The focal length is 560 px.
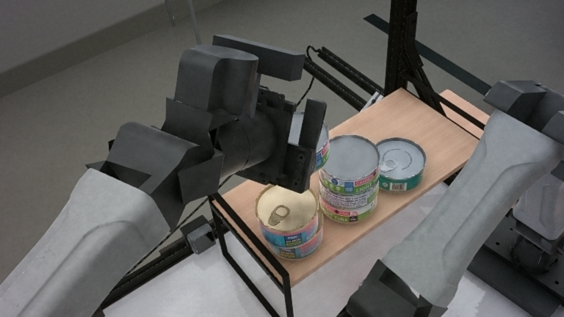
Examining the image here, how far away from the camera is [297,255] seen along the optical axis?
0.76 meters

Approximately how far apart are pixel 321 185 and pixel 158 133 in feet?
1.25

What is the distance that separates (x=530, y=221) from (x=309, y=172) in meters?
0.34

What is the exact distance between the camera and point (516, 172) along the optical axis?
1.610 feet

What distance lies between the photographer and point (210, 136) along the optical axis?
1.577 feet

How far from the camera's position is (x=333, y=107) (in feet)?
7.94

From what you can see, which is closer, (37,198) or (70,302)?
(70,302)

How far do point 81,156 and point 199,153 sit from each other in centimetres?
205.6

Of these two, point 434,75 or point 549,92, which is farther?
point 434,75

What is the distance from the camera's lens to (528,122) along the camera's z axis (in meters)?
0.56

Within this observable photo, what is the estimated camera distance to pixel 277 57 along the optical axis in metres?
0.52

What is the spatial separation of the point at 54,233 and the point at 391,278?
31.0 centimetres

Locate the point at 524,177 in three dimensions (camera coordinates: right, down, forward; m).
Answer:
(0.215, 0.017, 0.492)

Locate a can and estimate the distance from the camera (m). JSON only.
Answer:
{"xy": [394, 184], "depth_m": 0.819}

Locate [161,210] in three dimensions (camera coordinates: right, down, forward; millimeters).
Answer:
(-91, 40, 421)

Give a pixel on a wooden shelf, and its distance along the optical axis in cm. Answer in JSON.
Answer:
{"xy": [445, 147], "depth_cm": 88.9}

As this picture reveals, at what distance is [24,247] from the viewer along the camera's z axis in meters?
2.04

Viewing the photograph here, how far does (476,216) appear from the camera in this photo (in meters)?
0.50

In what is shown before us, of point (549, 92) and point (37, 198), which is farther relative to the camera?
point (37, 198)
